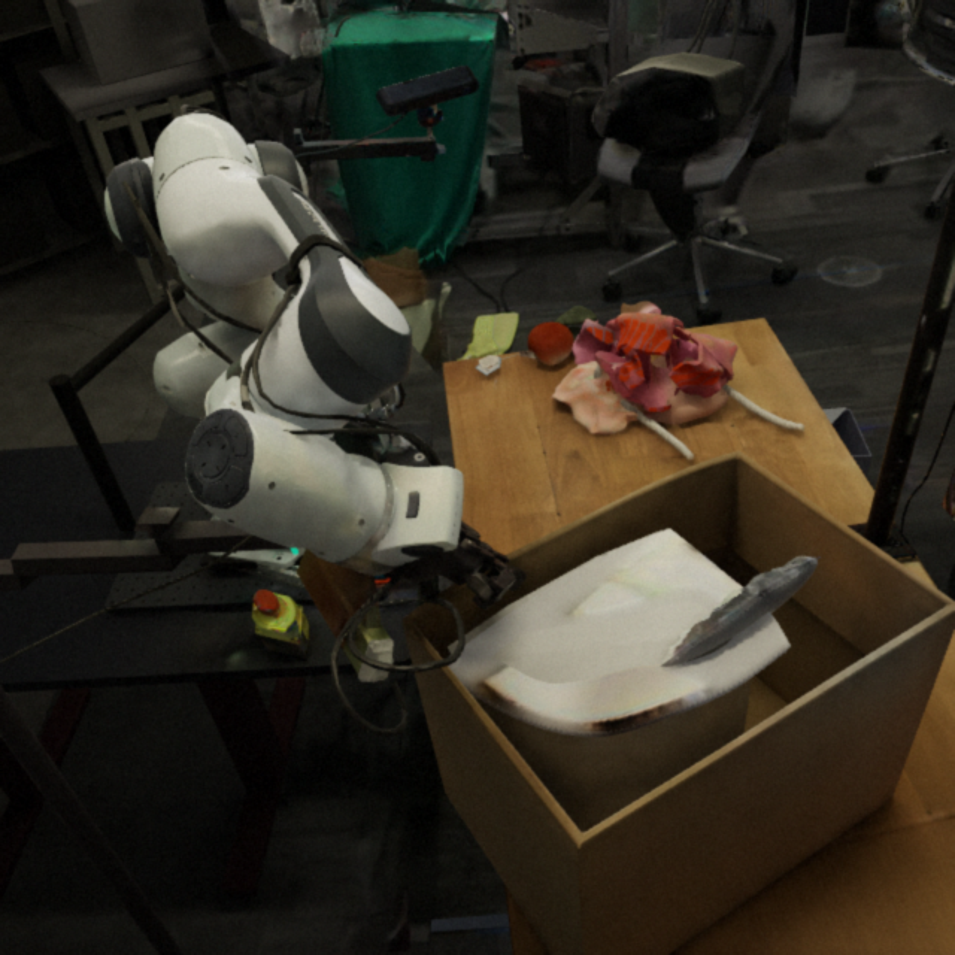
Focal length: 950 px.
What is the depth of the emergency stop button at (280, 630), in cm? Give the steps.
Physical size ≈ 8.3 cm
Opposite edges: (278, 651), (284, 595)
Size in the image = √((284 - 278)² + (651 - 595)²) = 56 px
Depth = focal length × physical size / size in the image = 950 × 8.3 / 56 = 140.8 cm
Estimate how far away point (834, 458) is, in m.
1.432
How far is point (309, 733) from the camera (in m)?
2.214
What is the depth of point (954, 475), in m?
1.858
